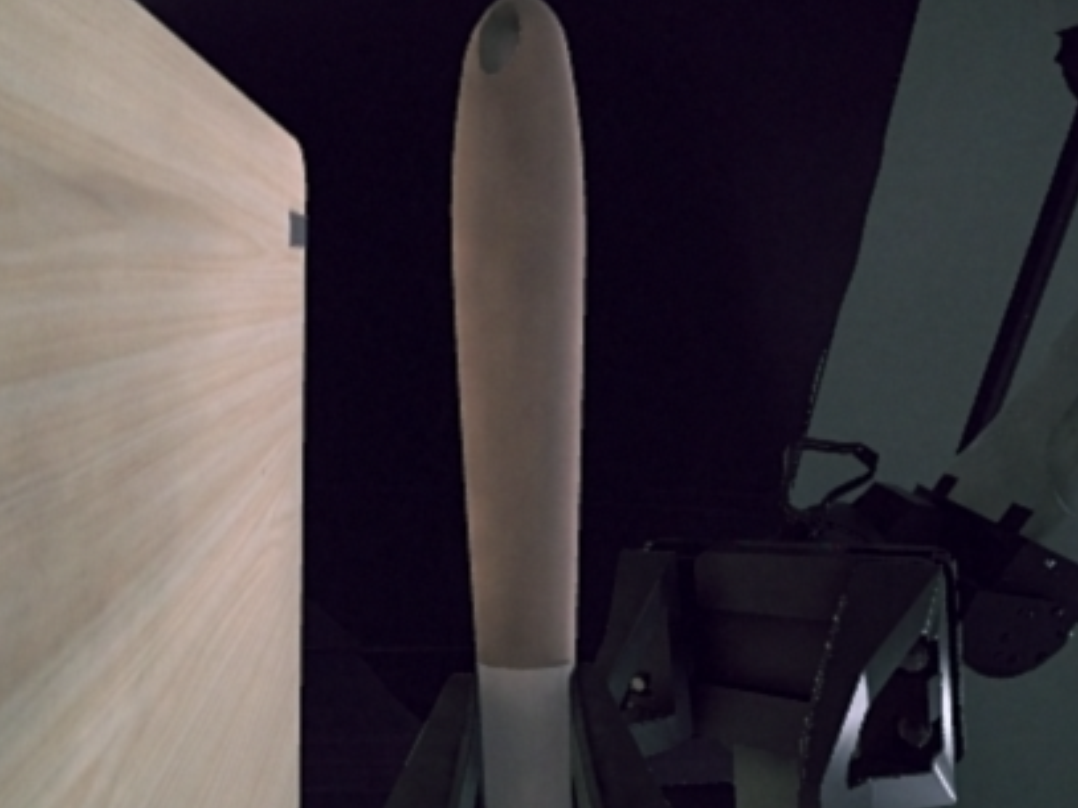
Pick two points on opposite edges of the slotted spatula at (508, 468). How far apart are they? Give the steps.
Physical size ≈ 1.8 cm
Opposite edges: (466, 468), (579, 468)
Apparent size = 579 - 466 = 113 px
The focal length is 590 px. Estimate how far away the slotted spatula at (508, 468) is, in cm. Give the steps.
Depth = focal length × physical size / apparent size = 590 × 1.8 / 113 = 9.4 cm
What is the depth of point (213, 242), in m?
0.262
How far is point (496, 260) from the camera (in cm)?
9.4
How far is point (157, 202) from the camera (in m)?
0.212
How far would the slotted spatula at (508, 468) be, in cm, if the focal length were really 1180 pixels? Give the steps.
Depth = focal length × physical size / apparent size = 1180 × 1.8 / 113 = 18.8 cm
